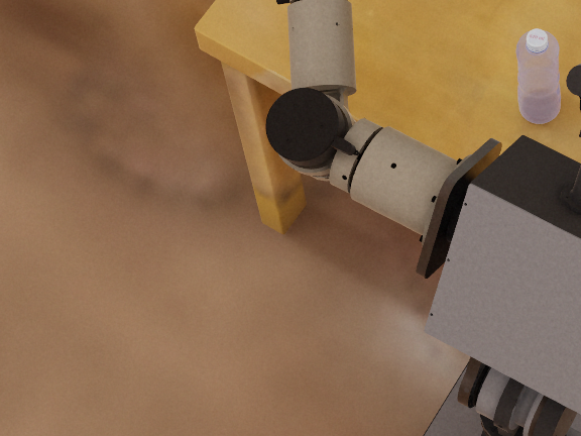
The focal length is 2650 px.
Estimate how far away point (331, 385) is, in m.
4.904
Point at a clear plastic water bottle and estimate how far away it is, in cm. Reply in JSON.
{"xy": [535, 76], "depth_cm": 417.6}
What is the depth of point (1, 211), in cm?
509.8
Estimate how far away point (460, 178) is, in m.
3.719
